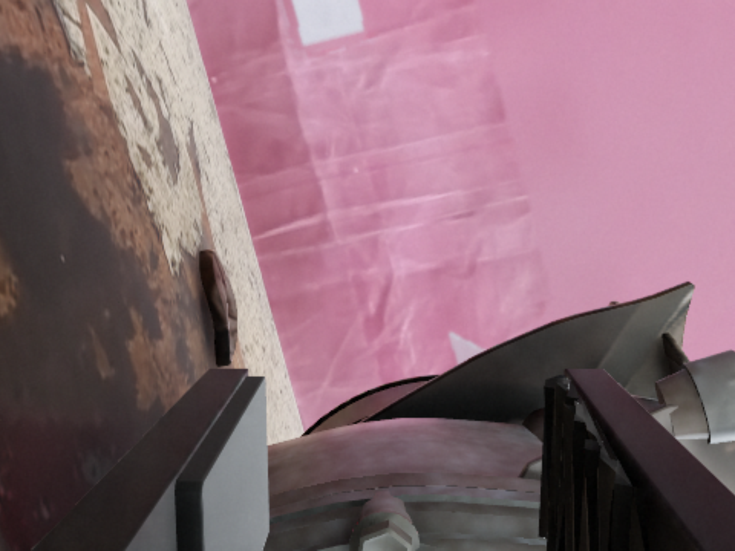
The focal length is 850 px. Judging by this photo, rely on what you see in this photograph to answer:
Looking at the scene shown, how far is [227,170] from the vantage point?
1.989ft

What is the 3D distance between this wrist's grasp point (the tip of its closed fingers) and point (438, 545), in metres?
0.056

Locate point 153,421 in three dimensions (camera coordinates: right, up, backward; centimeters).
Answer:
(-8.6, -5.9, -34.5)

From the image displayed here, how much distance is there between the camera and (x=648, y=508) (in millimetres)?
91

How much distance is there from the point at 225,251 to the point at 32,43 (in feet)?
0.803

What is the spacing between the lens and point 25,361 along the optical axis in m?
0.251

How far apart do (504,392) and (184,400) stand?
0.196m

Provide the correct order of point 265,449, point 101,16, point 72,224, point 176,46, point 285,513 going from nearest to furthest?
1. point 265,449
2. point 285,513
3. point 72,224
4. point 101,16
5. point 176,46

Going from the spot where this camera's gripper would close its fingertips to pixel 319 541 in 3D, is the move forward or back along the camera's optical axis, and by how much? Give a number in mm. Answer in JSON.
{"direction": "forward", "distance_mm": 52}

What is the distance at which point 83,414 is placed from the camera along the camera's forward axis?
28.2 centimetres

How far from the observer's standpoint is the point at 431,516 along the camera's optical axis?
0.193 meters

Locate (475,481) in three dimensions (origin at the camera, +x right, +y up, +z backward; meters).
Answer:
(0.026, -0.050, -0.207)

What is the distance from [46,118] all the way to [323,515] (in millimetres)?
187

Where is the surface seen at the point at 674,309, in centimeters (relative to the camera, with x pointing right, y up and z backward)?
(10.8, -1.2, -29.6)

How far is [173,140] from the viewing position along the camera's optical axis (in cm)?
47.7

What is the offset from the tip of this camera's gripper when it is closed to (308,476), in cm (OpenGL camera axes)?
(-2.3, -2.6, -9.6)

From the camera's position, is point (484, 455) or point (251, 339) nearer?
point (484, 455)

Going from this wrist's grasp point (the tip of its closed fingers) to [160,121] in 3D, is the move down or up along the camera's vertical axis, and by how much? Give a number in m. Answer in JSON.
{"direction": "up", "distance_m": 0.111}

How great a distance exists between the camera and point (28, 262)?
0.267 meters

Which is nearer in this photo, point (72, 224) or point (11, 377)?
point (11, 377)

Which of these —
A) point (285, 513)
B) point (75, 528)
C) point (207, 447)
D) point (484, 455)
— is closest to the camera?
point (75, 528)

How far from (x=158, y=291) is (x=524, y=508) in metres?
0.237

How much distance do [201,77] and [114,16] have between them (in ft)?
0.567

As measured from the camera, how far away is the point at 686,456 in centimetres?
9.8

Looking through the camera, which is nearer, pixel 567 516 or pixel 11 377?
pixel 567 516

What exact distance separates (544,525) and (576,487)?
0.029 meters

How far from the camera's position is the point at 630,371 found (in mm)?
299
